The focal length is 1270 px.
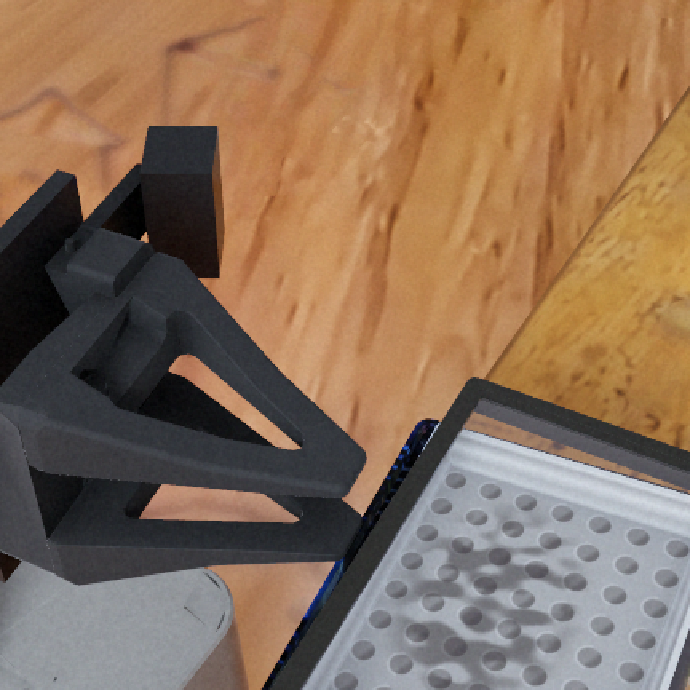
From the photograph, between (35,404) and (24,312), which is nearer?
(35,404)

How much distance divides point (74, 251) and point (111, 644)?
0.679 meters

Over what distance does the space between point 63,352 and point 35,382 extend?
0.012 metres

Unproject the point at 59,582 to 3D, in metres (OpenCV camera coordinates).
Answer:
(-0.229, 0.190, 1.001)

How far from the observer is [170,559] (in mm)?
327

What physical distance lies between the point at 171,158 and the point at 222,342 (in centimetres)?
8.5

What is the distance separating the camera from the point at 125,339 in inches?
12.84

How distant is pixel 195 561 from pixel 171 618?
669 millimetres

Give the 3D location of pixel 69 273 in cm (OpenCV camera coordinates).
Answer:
(-7.1, -1.9, 32.7)

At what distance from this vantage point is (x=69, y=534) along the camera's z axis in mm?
328

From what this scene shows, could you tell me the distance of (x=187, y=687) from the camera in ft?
3.057

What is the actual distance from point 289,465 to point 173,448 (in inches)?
1.13

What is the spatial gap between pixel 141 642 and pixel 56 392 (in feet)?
2.276

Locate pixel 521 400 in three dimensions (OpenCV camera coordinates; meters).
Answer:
(0.049, 0.016, 0.363)

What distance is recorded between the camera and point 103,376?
1.042ft

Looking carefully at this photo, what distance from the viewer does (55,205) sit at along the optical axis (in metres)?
0.327

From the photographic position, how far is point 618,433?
1.164 feet

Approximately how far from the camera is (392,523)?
0.327 meters

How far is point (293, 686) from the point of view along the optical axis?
0.289 meters
